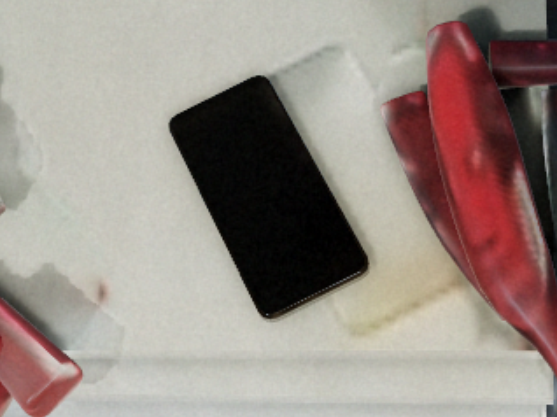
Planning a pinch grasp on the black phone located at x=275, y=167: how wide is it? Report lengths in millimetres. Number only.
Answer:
68
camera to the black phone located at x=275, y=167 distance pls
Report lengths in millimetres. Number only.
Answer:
690
